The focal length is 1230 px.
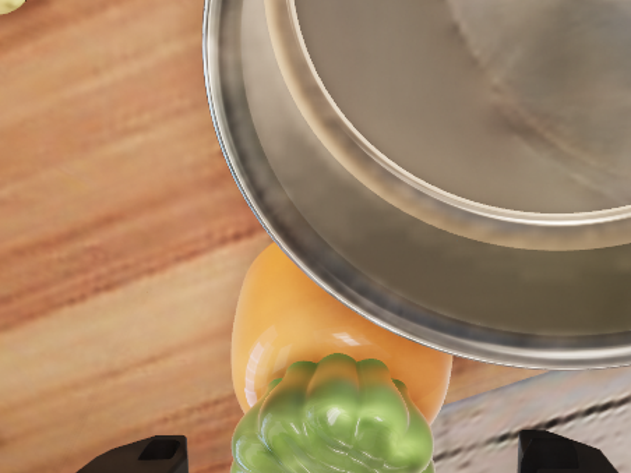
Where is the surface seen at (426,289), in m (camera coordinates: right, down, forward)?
(0.017, 0.008, 0.188)

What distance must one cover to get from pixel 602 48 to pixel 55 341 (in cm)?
11.2

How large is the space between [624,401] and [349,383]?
0.059 m

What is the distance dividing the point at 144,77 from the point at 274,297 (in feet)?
0.131

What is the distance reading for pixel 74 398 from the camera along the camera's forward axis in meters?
0.239

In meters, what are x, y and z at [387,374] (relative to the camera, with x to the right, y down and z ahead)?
(0.011, 0.021, 0.189)

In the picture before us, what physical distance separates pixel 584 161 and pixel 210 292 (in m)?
0.070

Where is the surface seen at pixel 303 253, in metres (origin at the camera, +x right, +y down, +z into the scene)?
(-0.002, 0.002, 0.176)

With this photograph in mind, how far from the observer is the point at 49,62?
0.644ft

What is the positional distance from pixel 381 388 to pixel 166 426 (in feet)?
0.242

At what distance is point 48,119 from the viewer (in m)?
0.202

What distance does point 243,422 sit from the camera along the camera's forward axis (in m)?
0.185

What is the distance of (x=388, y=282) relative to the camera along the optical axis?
0.604 feet

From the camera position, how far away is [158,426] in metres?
0.242

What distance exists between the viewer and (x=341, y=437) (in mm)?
177

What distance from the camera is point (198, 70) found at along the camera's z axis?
19.5 centimetres

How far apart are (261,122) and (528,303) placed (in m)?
0.053

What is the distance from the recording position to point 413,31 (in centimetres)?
18.7
